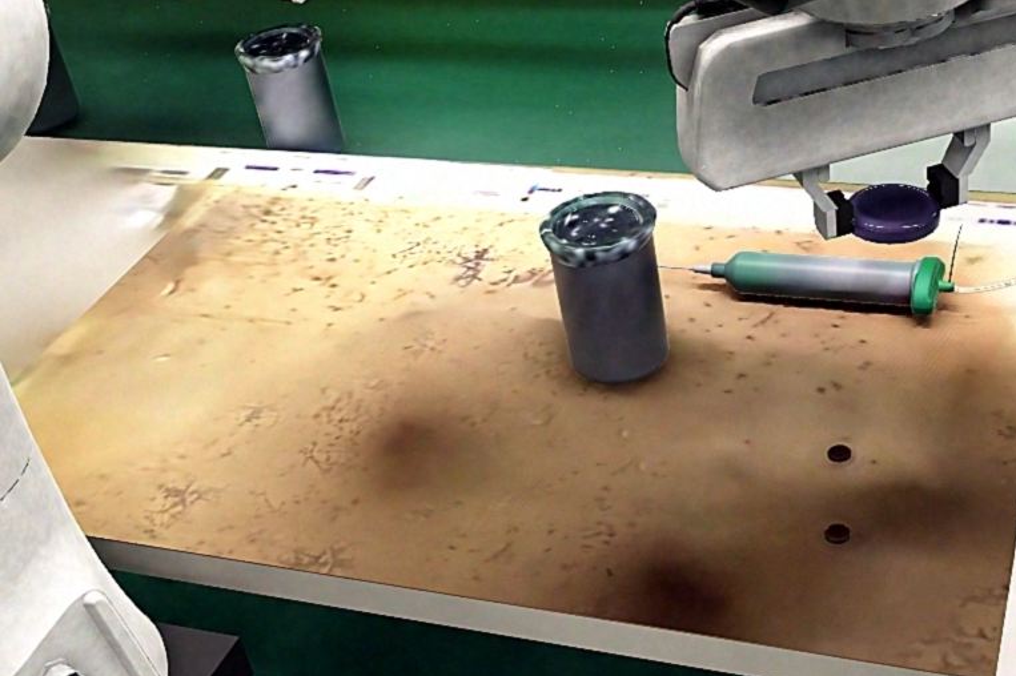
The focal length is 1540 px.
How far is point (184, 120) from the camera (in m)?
1.31
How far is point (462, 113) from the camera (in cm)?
126.3
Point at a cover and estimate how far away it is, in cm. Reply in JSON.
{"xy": [880, 208], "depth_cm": 75.8}
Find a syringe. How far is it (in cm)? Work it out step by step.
Pixel: (783, 266)
Edges: (692, 271), (913, 282)
Span in pixels = √((913 - 692)² + (282 - 271)²) = 221 px
Real span ≈ 14.1 cm
Depth = focal length × real span / span in pixels = 1540 × 14.1 / 221 = 98.3 cm
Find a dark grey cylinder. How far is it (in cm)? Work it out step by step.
Pixel: (609, 310)
Edges: (595, 193), (613, 384)
Span in pixels = √((613 - 595)² + (384 - 193)²) = 192 px
Real span ≈ 11.1 cm
Depth = focal length × real span / span in pixels = 1540 × 11.1 / 192 = 89.0 cm
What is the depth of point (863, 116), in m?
0.71
